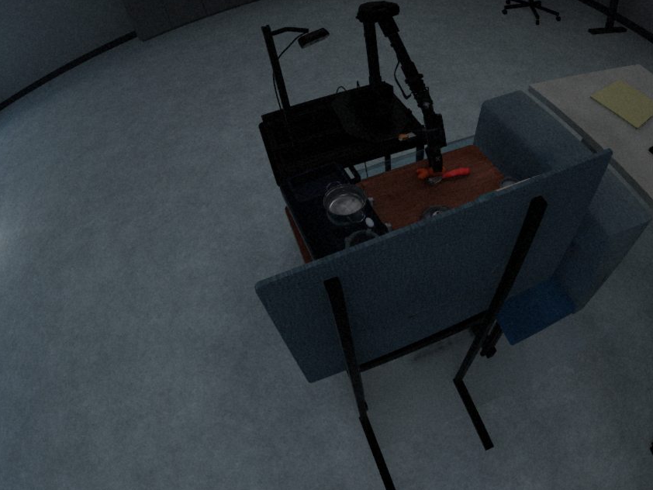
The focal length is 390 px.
From the lens, the silver pot located at (350,205) is about 93 cm away.
Of the surface at (414,175) and the surface at (434,321), nearest the camera position is the surface at (434,321).
The surface at (330,194) lies at roughly 93 cm from the camera.
